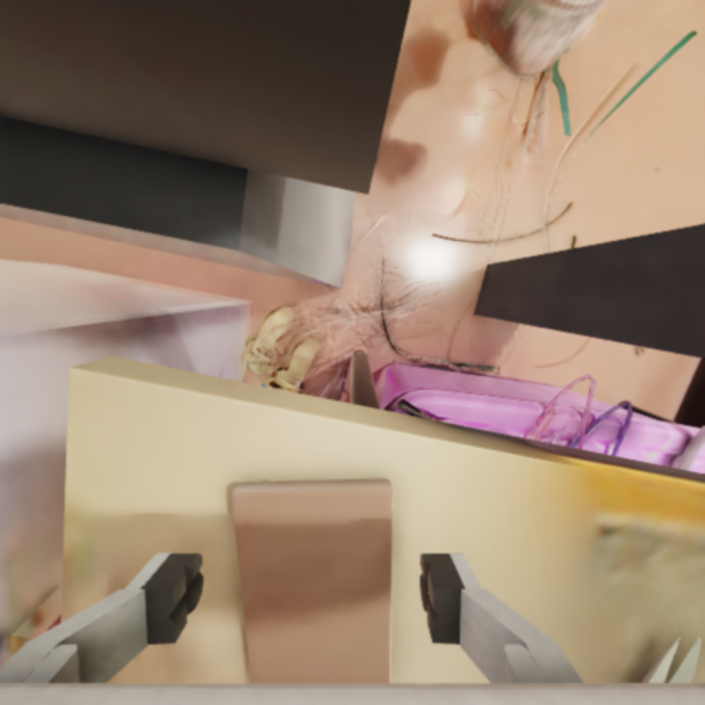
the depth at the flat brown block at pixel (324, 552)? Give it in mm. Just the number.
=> 137
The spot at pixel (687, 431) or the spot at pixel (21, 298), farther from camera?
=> spot at pixel (687, 431)
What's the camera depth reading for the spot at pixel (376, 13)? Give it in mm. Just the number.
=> 13
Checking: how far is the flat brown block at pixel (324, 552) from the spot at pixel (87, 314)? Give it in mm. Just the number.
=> 359
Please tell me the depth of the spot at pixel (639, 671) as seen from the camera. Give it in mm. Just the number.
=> 166
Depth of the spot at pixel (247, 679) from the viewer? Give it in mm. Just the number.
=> 163
